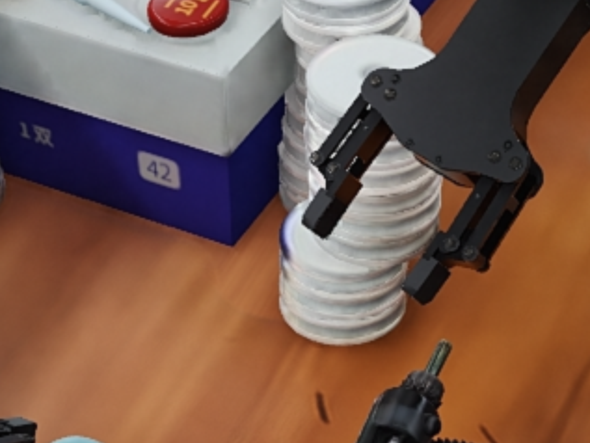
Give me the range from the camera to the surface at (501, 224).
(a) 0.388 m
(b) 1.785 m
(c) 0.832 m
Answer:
c
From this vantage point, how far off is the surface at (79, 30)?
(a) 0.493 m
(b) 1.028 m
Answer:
b
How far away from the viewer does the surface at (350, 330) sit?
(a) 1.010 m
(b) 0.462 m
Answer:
a
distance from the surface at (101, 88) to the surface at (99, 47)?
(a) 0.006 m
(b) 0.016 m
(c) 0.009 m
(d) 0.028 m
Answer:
d
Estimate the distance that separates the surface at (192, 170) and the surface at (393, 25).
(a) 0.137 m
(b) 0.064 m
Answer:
a
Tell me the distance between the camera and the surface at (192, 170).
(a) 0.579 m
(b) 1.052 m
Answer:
b
